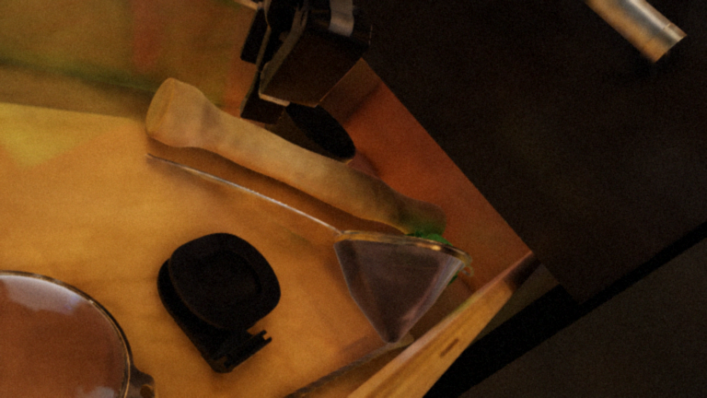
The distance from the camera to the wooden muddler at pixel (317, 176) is 35 centimeters.
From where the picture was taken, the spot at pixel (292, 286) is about 29 centimeters away.
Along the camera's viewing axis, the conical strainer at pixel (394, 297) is 30 centimeters out.
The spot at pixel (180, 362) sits 20 centimeters from the camera.
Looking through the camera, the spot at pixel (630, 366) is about 24 centimeters away.
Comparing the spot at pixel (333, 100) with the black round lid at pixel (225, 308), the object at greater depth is the spot at pixel (333, 100).
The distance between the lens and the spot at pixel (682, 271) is 23 centimeters.
